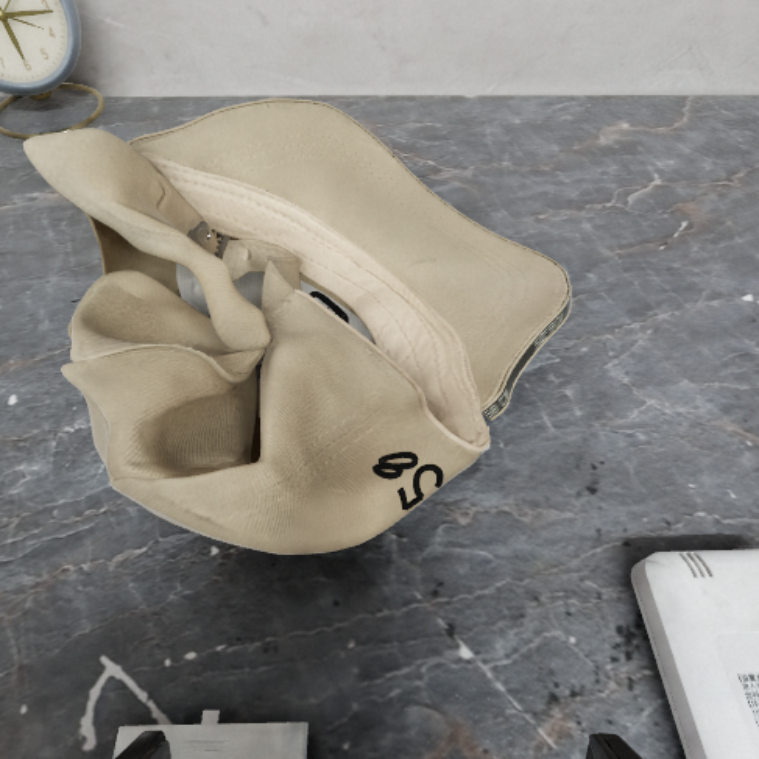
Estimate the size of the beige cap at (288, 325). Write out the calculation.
True size: about 19.8 cm
Edges: (67, 363), (568, 279)
Size in pixels = sqrt((568 - 67)^2 + (363 - 279)^2) = 508 px
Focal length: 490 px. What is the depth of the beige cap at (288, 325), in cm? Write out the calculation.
Depth = focal length * true size / size in pixels = 490 * 19.8 / 508 = 19.1 cm
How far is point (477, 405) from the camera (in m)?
0.158
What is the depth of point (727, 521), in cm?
18.5
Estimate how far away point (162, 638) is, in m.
0.162
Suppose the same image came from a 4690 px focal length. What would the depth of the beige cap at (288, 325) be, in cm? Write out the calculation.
Depth = focal length * true size / size in pixels = 4690 * 19.8 / 508 = 182.8 cm
